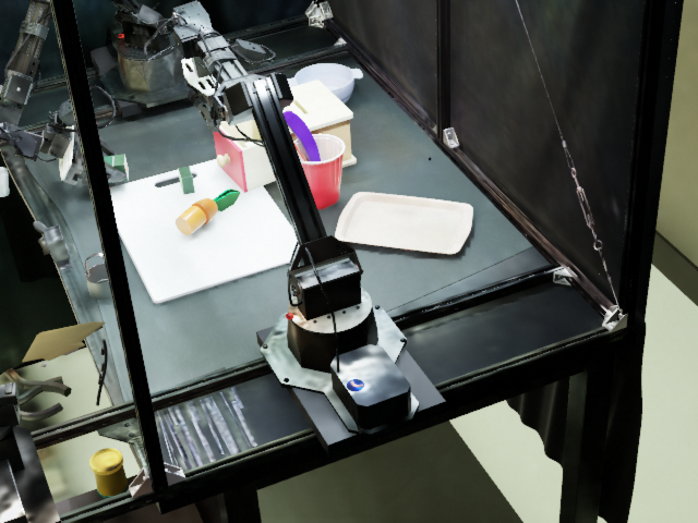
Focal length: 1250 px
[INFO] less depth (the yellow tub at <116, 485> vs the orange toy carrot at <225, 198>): The yellow tub.
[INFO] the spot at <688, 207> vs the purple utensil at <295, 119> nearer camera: The purple utensil at <295, 119>.
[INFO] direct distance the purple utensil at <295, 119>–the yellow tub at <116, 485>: 70 centimeters.
